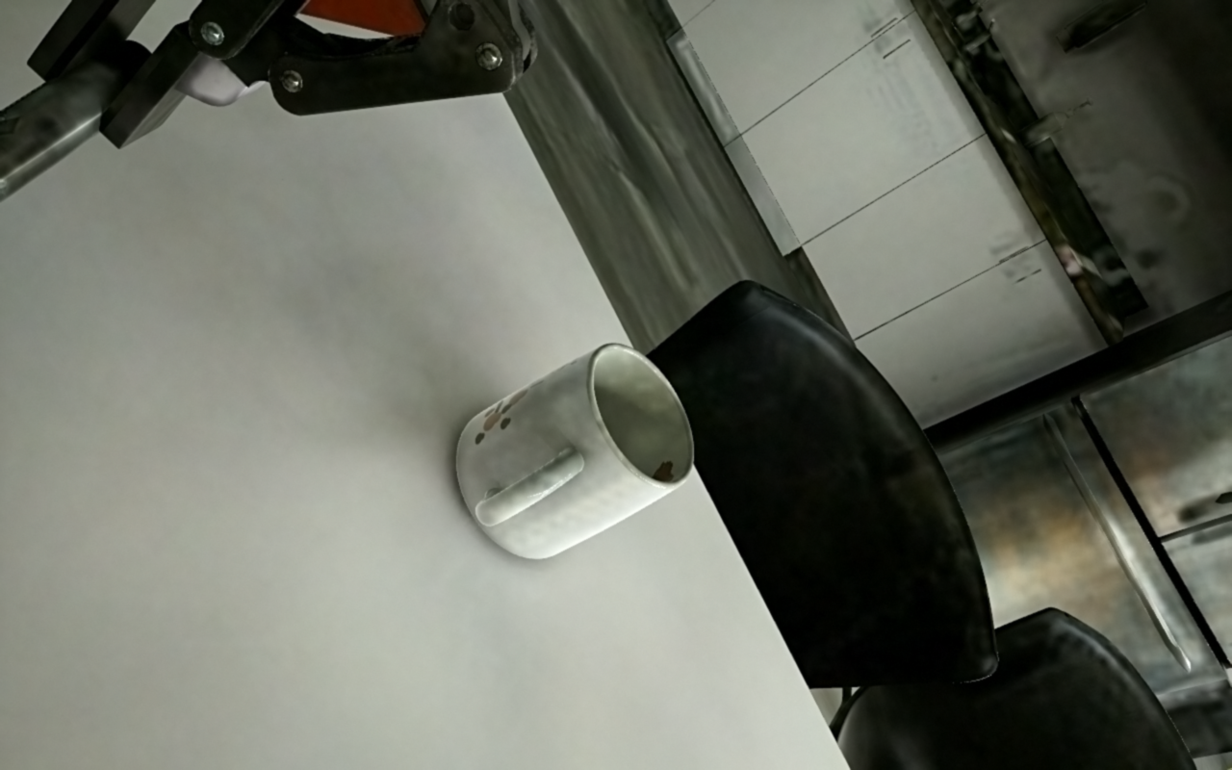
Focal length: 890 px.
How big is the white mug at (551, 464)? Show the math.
Actual size ~ 13.5 cm
Endpoints: (469, 510), (676, 395)
Apparent size = sqrt((676 - 469)**2 + (510 - 395)**2) = 237 px
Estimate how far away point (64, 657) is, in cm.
31.8
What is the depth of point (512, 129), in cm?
72.9
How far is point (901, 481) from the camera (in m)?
0.94
